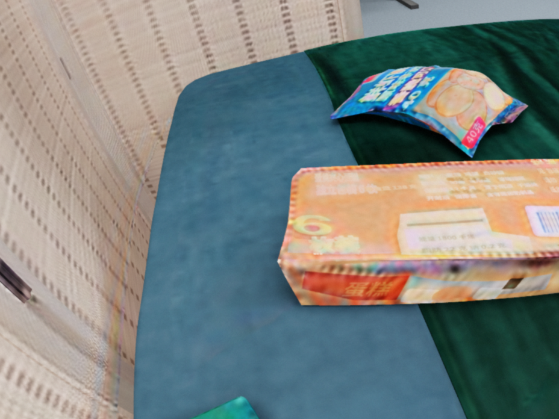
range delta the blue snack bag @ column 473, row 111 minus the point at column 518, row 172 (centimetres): 8.6
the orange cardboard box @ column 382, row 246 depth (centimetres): 22.2
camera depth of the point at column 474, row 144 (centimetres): 31.8
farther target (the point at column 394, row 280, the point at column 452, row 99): point at column 452, row 99
